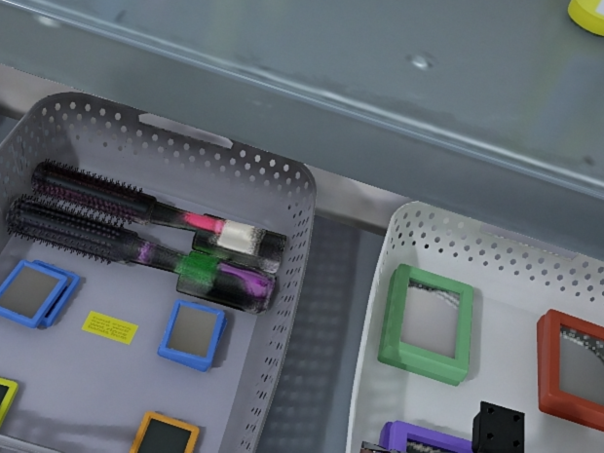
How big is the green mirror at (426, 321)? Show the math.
Real size ≈ 7.3 cm
Endpoints: (388, 315), (471, 329)
Apparent size = √((471 - 388)² + (329 - 315)²) = 84 px
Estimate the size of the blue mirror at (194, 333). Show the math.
Real size ≈ 4.2 cm
Endpoints: (166, 326), (218, 339)
Apparent size = √((218 - 166)² + (339 - 326)²) = 54 px
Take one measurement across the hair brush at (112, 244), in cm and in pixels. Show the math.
Real size ≈ 22.9 cm
Endpoints: (8, 209), (270, 298)
Apparent size = √((270 - 8)² + (298 - 209)²) = 277 px
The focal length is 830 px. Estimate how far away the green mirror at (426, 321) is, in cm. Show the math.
Distance from the camera = focal length × real size / apparent size = 830 × 7.3 / 84 = 72.1 cm
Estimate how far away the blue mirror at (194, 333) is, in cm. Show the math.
Distance from the camera = focal length × real size / apparent size = 830 × 4.2 / 54 = 64.6 cm
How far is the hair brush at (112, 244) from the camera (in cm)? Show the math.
Distance from the camera = focal length × real size / apparent size = 830 × 22.9 / 277 = 68.6 cm
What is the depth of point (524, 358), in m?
0.728
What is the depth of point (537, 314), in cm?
77.1
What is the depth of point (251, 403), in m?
0.607
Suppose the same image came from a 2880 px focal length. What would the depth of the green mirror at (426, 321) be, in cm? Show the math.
Distance from the camera = focal length × real size / apparent size = 2880 × 7.3 / 84 = 250.3 cm
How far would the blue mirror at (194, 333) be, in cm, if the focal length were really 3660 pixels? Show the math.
Distance from the camera = focal length × real size / apparent size = 3660 × 4.2 / 54 = 284.7 cm
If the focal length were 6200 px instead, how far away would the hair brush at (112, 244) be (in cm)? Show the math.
Distance from the camera = focal length × real size / apparent size = 6200 × 22.9 / 277 = 512.6 cm
